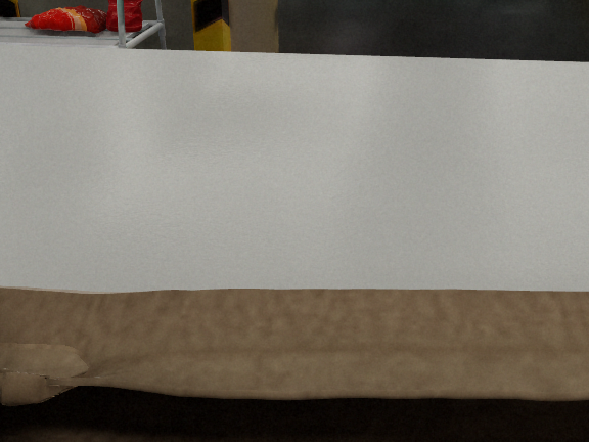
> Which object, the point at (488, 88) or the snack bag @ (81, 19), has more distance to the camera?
the snack bag @ (81, 19)
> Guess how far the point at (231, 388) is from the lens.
19.2 centimetres
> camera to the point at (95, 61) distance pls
60.7 centimetres
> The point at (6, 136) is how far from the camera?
46.3 centimetres
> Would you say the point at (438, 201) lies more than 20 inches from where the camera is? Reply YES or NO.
NO
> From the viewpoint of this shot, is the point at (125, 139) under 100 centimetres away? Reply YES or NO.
YES
